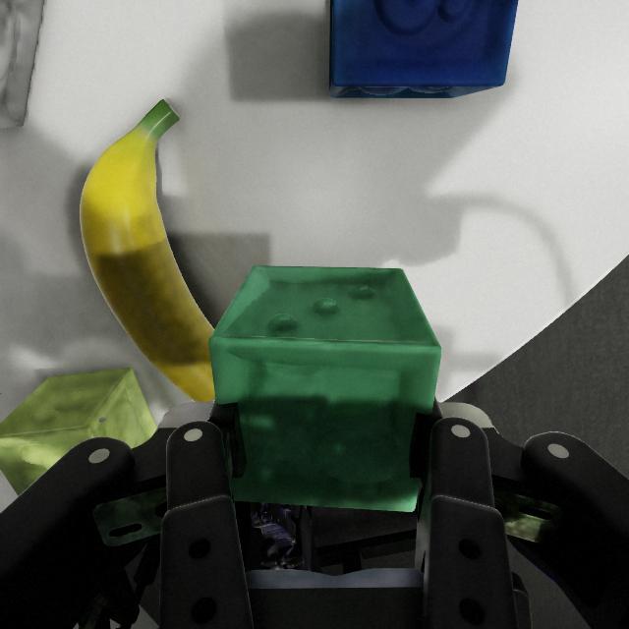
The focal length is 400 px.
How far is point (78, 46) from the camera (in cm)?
16.5
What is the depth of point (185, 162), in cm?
18.6
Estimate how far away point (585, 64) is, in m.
0.169
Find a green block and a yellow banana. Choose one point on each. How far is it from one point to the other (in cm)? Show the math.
Green block: pixel (288, 343), depth ≈ 9.1 cm
Yellow banana: pixel (145, 265), depth ≈ 17.7 cm
Gap across the image ≈ 7.5 cm
Depth gap = 17.7 - 9.1 = 8.6 cm
Distance = √(gap across the image² + depth gap²) = √(7.5² + 8.6²) = 11.4 cm
